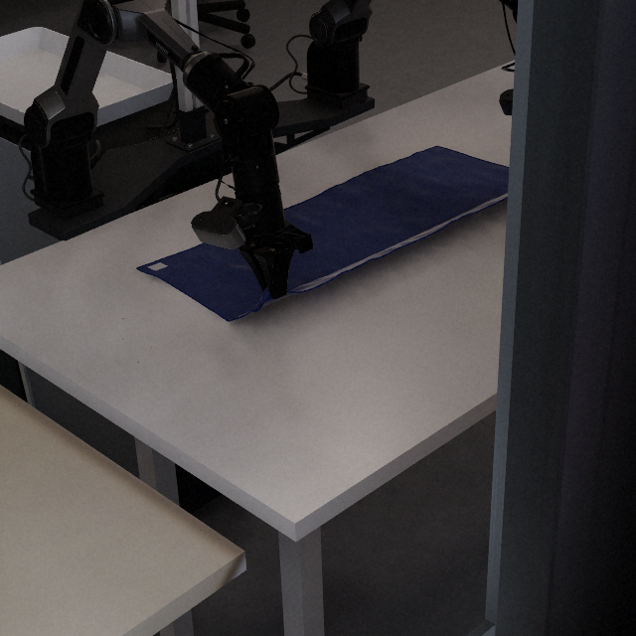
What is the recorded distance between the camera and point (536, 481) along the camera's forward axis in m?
0.84

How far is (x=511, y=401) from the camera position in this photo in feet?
2.56

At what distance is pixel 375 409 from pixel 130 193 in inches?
27.47

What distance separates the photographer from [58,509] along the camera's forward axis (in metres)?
1.31

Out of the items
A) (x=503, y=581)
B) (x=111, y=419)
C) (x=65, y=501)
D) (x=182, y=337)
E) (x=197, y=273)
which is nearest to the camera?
(x=503, y=581)

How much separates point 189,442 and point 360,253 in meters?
0.50

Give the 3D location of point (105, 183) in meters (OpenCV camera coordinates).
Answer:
(-0.343, -0.218, 1.988)

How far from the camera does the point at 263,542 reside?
2.39 m

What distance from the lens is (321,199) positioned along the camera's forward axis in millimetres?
1954

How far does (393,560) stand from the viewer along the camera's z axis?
233.0 cm

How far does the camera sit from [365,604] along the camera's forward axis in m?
2.23

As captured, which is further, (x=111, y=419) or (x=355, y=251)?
(x=355, y=251)

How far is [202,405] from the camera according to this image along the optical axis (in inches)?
57.68

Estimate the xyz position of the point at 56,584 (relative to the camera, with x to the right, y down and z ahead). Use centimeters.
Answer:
(-25.7, 26.2, 120.6)

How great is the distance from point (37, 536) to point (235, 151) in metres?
0.52

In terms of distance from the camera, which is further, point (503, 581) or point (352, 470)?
point (352, 470)

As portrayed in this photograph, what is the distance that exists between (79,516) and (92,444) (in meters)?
1.15

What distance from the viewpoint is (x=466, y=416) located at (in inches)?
56.74

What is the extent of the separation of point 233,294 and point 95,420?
30.90 inches

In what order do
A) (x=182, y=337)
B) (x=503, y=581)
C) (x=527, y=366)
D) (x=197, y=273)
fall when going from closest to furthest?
(x=527, y=366), (x=503, y=581), (x=182, y=337), (x=197, y=273)

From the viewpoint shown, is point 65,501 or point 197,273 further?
point 197,273

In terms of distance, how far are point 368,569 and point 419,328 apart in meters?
0.84

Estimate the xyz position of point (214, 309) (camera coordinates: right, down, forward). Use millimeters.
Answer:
(-140, -11, 1660)
